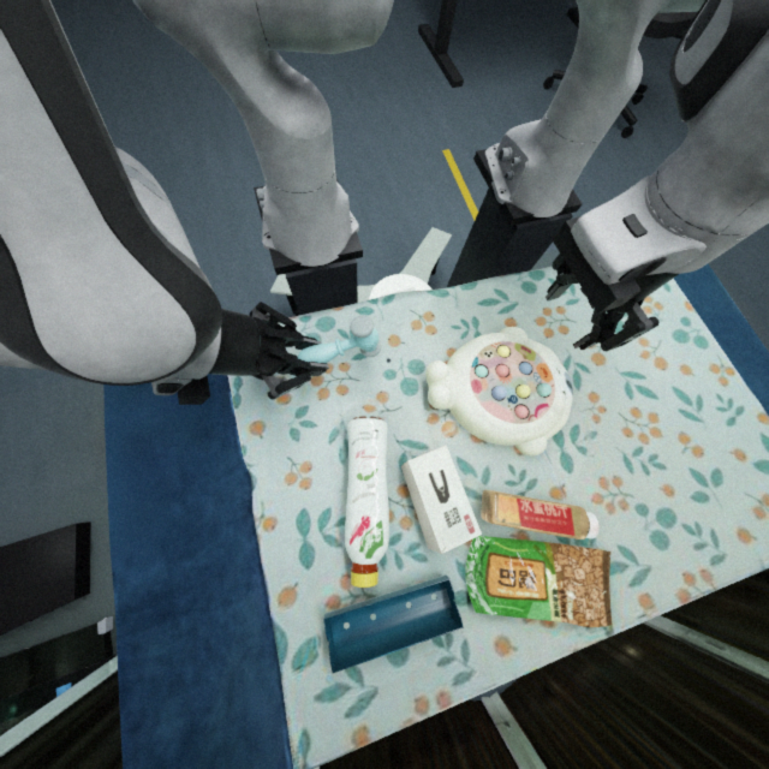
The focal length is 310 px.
the brown drink bottle @ (x=492, y=505)_width: 45 millimeters
approx. length of the brown drink bottle @ (x=492, y=505): 151 millimeters
the dark teal case @ (x=391, y=607) actual length: 177 millimeters
the light blue toy mallet distance from lens: 456 millimeters
the brown drink bottle @ (x=492, y=505) depth: 440 millimeters
